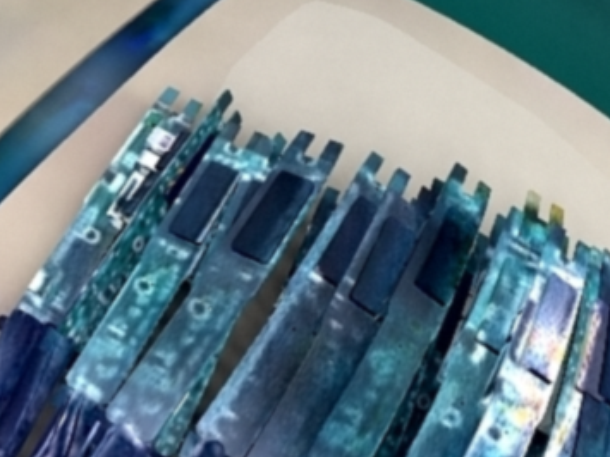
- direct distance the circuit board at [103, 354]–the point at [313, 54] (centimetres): 14.6
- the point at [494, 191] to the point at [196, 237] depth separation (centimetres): 5.7
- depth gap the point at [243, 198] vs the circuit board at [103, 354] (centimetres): 2.3
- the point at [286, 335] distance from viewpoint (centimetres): 12.7
